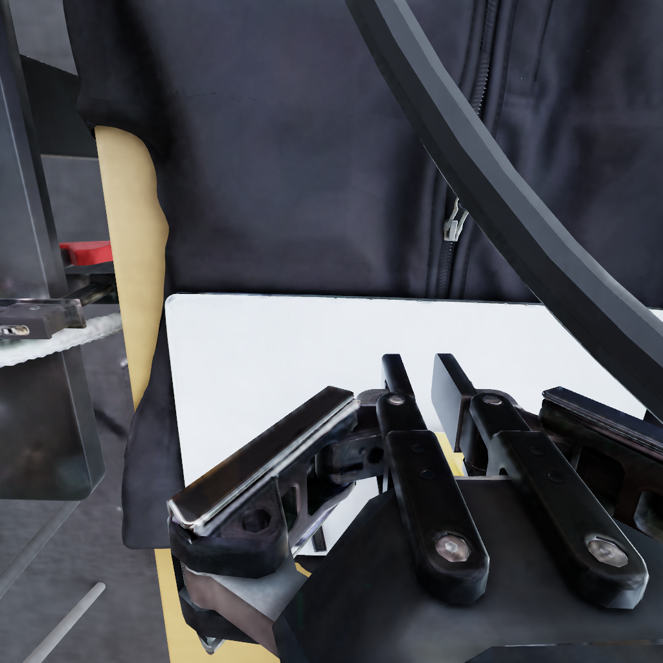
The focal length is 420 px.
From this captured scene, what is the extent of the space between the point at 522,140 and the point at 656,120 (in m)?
0.059

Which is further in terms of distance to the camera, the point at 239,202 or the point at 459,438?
the point at 239,202

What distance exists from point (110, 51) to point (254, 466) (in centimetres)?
21.8

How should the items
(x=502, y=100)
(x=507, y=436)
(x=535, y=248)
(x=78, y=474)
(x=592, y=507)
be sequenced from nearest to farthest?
(x=535, y=248), (x=592, y=507), (x=507, y=436), (x=502, y=100), (x=78, y=474)

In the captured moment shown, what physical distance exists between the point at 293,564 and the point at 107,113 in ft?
0.762

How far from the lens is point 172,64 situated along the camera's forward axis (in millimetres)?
176

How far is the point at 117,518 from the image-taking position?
50.72 inches

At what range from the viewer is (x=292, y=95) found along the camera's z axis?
19.8cm

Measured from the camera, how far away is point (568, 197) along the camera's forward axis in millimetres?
229

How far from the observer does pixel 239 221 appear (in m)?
0.218

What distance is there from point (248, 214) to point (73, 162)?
37.30 inches

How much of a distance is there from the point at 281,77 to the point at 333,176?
0.053 metres

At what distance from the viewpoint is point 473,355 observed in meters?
0.253

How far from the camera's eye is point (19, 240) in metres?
0.255

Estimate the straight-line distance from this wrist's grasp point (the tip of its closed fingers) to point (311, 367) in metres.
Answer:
0.098

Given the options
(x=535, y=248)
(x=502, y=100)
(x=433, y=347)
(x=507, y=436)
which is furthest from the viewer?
(x=433, y=347)

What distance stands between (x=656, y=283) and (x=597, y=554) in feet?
0.810

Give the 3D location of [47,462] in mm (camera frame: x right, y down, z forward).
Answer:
(-212, 98, 313)

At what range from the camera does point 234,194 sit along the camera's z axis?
0.211m

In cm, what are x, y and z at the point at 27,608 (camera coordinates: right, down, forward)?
(-104.0, 94.9, 143.5)

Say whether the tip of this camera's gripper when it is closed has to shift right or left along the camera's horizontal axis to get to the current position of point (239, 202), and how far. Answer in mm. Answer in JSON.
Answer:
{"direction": "left", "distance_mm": 81}

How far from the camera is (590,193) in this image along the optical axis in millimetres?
223

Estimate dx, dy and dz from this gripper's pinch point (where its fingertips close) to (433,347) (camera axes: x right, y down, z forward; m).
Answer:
(0.027, -0.008, 0.080)

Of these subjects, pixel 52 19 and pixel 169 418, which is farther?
pixel 52 19

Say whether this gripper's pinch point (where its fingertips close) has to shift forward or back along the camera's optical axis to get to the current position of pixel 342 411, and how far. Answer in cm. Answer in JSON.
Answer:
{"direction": "back", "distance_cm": 5.5}

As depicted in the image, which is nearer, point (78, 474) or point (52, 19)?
point (78, 474)

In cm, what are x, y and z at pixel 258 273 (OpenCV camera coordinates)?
(-4.2, -3.3, 23.8)
